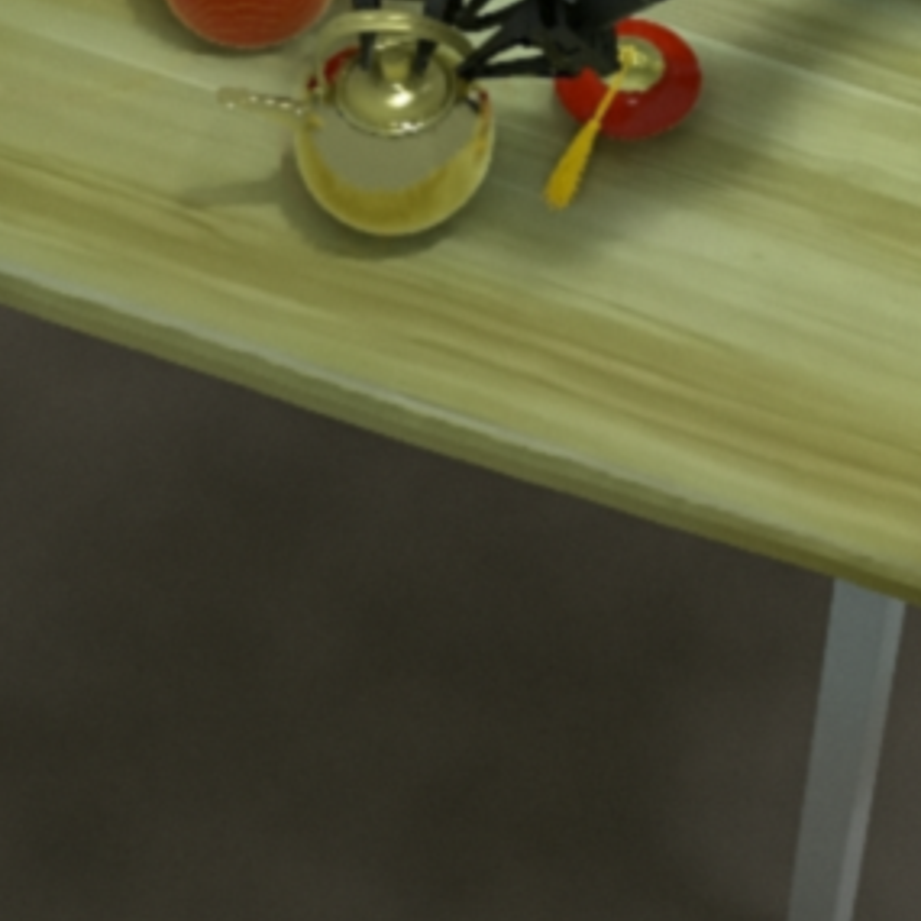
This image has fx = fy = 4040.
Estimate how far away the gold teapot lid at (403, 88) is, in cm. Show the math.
Real size: about 8.0 cm
Endpoints: (333, 88), (455, 88)
Apparent size = 455 - 333 = 122 px
Distance from the camera = focal length * real size / apparent size = 4040 * 8.0 / 122 = 264.9 cm
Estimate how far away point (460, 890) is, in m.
3.23
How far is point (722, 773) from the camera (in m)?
3.31
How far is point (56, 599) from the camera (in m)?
3.37
